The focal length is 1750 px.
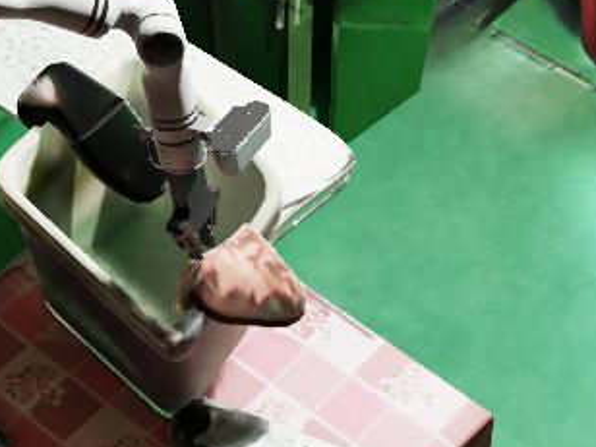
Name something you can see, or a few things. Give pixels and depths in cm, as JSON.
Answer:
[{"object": "reddish-brown cloth", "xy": [235, 269], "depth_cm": 215.3}]

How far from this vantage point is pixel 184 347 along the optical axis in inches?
84.16

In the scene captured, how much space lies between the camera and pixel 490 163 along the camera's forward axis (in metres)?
3.756

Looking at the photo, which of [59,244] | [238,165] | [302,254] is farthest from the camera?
[302,254]

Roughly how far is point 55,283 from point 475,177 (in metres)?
1.546

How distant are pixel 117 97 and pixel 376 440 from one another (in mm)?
571

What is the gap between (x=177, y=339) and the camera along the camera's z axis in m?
2.126

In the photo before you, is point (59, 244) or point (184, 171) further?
point (59, 244)

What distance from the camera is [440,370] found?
3.346 meters

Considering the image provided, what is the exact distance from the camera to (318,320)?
2.467 m

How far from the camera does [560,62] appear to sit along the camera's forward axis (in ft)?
13.110

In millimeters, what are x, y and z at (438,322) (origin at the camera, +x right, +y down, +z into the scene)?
(277, 195, 3433)

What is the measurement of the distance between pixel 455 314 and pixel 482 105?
2.074ft

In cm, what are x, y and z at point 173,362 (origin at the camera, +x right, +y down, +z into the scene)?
(-15.7, 17.6, 220.5)

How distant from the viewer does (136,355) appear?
2275 millimetres

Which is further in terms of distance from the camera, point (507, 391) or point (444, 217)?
point (444, 217)

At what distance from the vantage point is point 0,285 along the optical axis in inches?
98.52

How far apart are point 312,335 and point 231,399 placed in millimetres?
154
